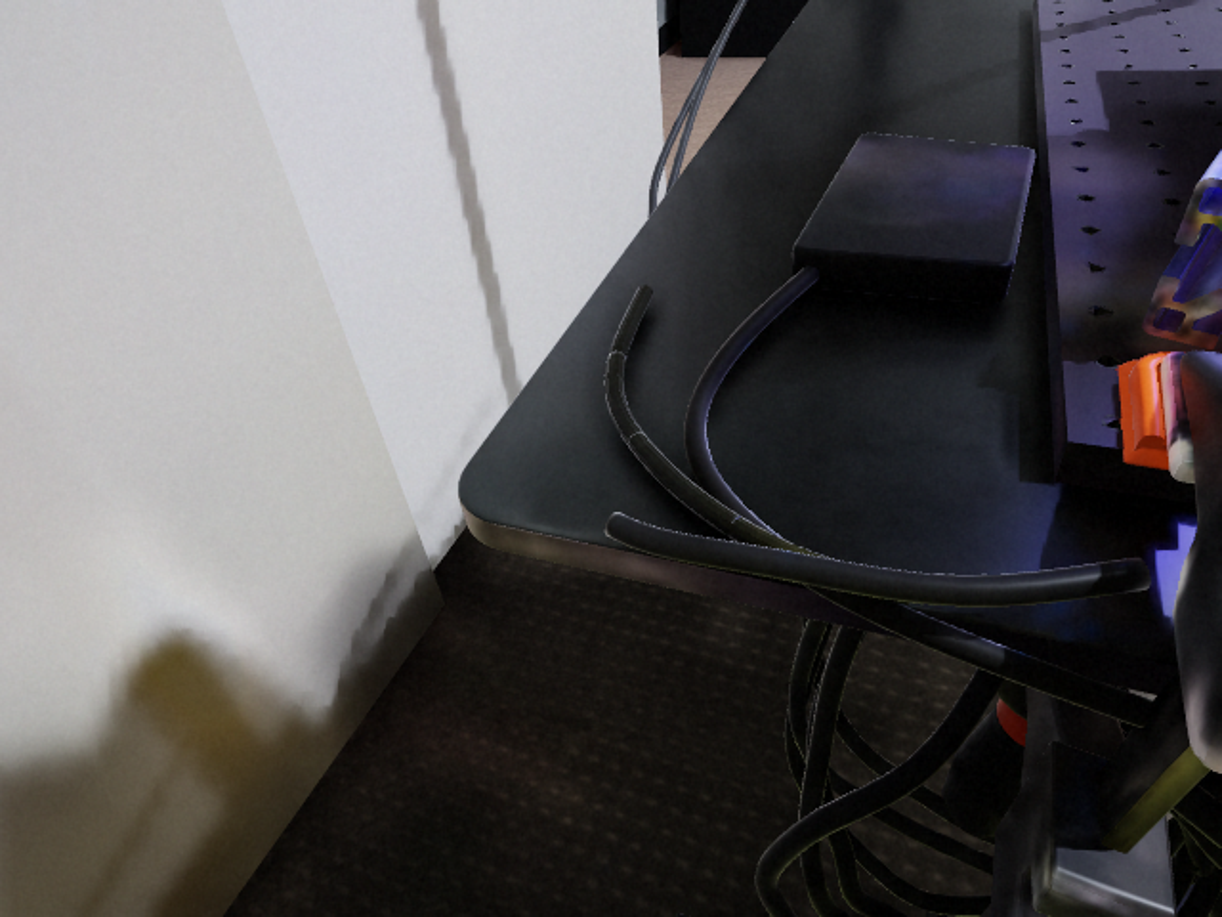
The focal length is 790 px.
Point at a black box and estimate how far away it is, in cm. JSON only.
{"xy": [927, 243], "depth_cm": 25.1}
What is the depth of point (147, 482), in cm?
65.4
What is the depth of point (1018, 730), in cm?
24.8
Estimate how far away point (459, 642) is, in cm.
107.1
